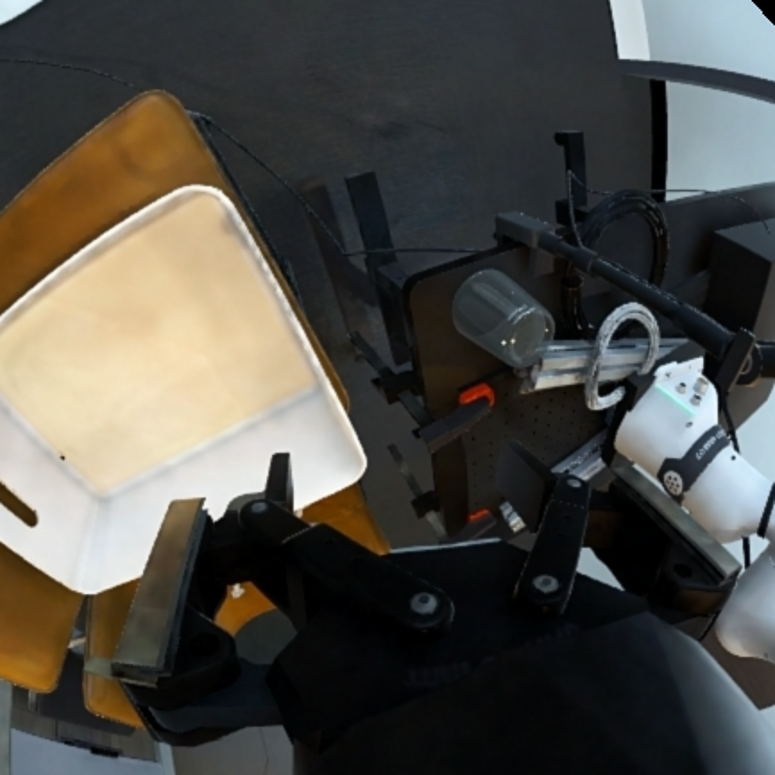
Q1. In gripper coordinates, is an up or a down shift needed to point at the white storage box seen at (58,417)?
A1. Down.

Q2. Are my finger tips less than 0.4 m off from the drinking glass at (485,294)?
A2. Yes.

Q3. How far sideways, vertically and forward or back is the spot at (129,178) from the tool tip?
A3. Left: 0.205 m; up: 0.177 m; forward: 0.216 m.

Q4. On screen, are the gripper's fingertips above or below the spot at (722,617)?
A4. Above.

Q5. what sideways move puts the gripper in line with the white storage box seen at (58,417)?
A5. Left: 0.352 m.

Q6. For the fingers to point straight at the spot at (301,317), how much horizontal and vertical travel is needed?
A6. Left: 0.048 m; up: 0.021 m.

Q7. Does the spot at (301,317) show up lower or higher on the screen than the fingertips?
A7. Higher.

